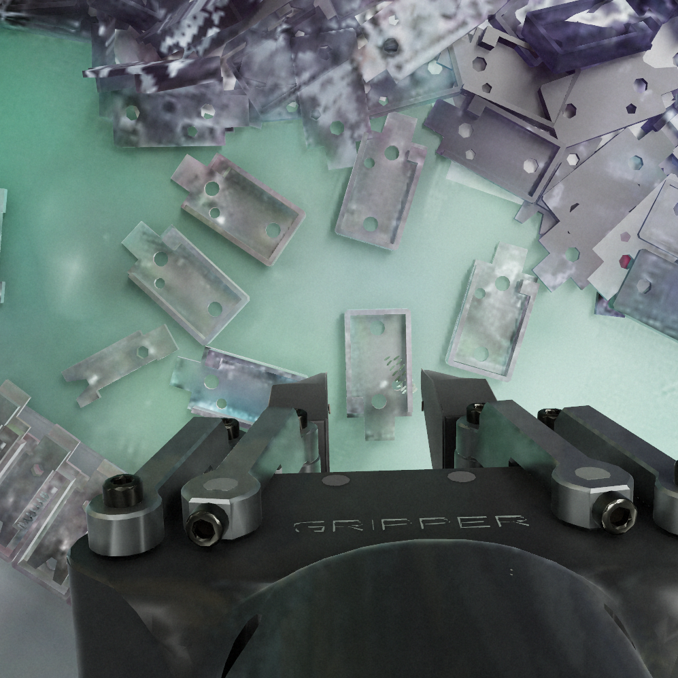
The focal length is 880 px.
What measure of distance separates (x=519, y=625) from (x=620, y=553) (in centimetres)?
4.3

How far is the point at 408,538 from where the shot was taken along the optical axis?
0.396 ft

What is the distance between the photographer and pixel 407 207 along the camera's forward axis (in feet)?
0.81

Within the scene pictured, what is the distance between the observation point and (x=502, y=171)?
9.83 inches

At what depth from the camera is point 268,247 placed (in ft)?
0.82

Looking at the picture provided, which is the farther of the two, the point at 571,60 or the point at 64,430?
the point at 64,430

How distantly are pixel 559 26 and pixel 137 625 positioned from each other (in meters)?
0.20

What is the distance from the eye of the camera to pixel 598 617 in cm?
8.8

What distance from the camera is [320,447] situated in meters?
0.18

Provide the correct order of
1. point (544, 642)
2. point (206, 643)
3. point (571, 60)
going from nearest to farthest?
point (544, 642), point (206, 643), point (571, 60)

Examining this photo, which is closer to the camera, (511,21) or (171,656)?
(171,656)

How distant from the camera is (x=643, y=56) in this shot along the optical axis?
9.59 inches

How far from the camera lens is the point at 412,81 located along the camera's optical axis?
24.9 centimetres

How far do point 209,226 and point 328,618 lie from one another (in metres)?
0.18

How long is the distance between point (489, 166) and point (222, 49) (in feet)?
0.27

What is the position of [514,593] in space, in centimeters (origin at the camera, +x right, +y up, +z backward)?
(1.6, -2.4, -8.4)

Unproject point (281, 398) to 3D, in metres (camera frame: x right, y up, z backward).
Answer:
(-0.012, -0.013, -0.190)
